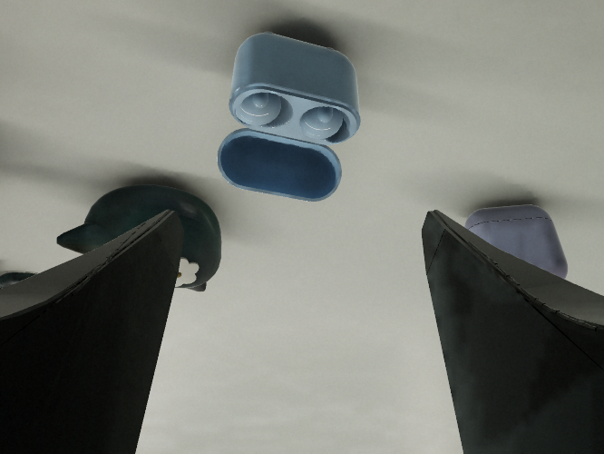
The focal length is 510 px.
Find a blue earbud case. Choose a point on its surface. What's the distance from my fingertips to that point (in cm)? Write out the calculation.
Where the fingertips would meet: pixel (300, 205), depth ≈ 14.4 cm
Blue earbud case: pixel (270, 161), depth ≈ 19.4 cm
Forward = object depth - fingertip depth = 19.4 - 14.4 = 5.0 cm
Right of the fingertips ≈ -1.3 cm
Down from the fingertips ≈ -1.6 cm
Total distance = sqrt(forward^2 + right^2 + down^2) = sqrt(5.0^2 + (-1.3)^2 + (-1.6)^2) = 5.4 cm
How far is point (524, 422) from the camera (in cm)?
8.5
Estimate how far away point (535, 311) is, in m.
0.080
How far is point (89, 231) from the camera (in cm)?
24.1
